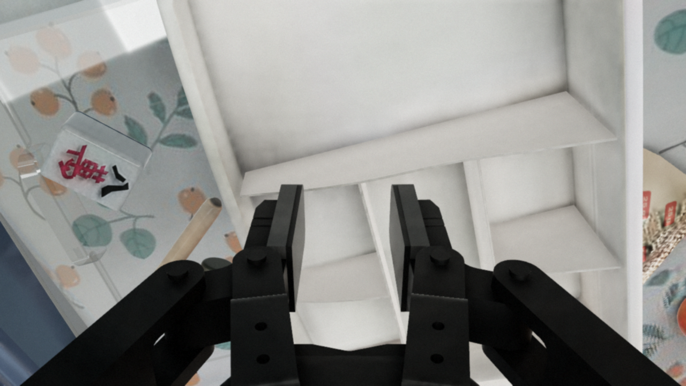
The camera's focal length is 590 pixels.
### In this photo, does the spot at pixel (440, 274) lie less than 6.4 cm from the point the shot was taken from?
no

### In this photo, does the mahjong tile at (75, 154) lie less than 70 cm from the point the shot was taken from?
yes

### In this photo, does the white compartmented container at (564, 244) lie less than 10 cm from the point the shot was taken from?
no

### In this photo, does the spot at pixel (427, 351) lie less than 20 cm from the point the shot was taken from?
yes

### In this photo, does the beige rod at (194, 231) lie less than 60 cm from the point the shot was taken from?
yes

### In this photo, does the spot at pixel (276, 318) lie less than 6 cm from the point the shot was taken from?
no

